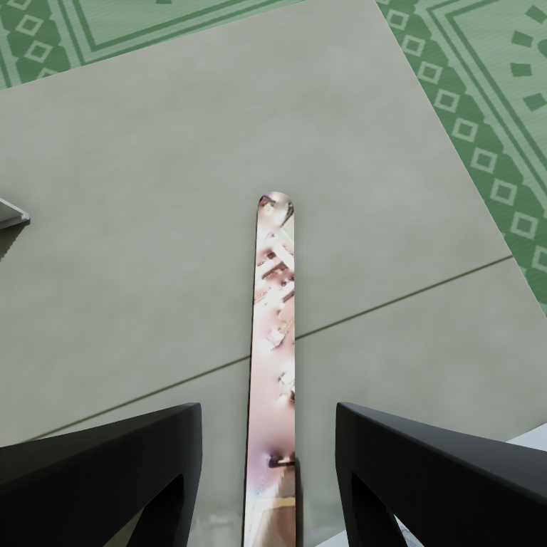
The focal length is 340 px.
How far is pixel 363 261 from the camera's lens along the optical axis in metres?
0.117

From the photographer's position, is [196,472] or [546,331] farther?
[546,331]

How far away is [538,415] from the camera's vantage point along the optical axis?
0.350 ft

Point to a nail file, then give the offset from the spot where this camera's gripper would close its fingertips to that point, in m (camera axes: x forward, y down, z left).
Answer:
(275, 479), offset (0.025, 0.025, -0.001)

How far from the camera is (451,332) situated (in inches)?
4.40

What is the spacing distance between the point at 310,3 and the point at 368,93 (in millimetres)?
48

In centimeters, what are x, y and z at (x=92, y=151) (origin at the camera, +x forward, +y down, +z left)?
(12.5, -4.5, 6.7)

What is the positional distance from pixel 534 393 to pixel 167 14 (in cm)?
52.1

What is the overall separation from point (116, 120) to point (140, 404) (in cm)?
10.3

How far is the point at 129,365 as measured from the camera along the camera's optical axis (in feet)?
0.357

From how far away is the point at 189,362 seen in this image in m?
0.109

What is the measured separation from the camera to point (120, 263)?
0.116 metres

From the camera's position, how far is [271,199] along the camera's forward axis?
11.8 cm

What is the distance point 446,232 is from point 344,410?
8.4 cm

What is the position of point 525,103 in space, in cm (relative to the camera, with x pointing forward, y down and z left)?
(39.6, -19.9, -29.5)

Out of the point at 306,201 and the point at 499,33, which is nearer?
the point at 306,201

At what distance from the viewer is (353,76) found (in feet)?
0.435
